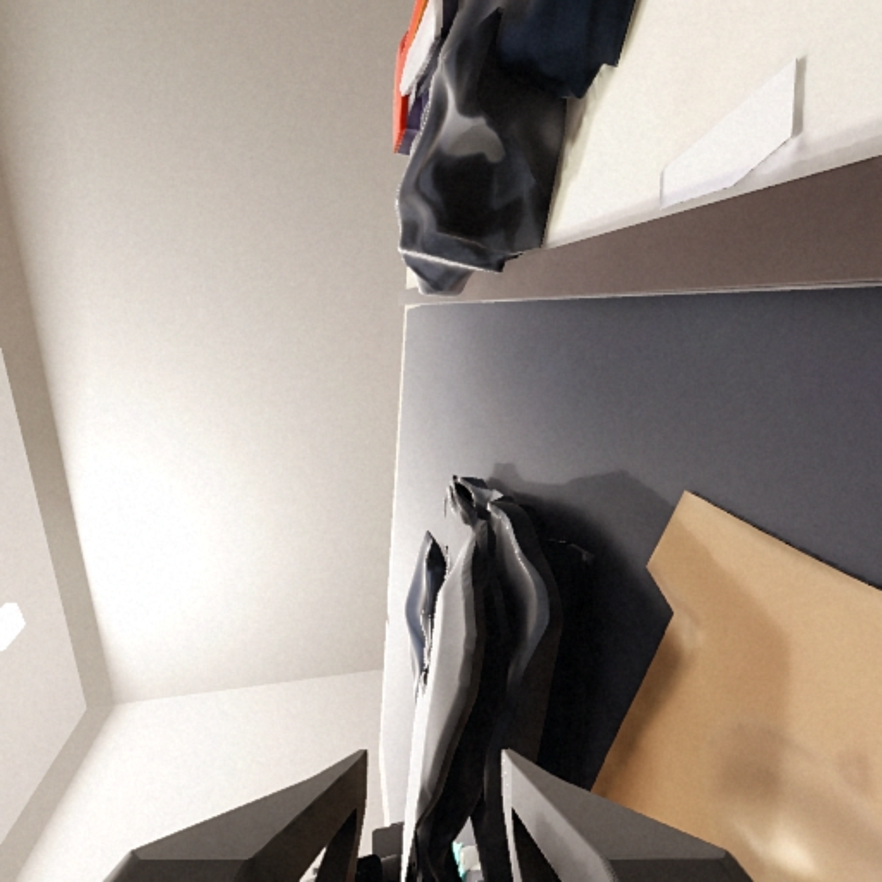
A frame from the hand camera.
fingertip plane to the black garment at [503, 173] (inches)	6.6
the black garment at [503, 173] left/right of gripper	right
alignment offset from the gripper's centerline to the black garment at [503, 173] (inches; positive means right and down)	(+2.1, -13.6)
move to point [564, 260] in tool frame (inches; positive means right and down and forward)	(+3.6, -9.8, +5.5)
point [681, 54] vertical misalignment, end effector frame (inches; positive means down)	-12.1
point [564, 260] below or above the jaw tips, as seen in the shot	above
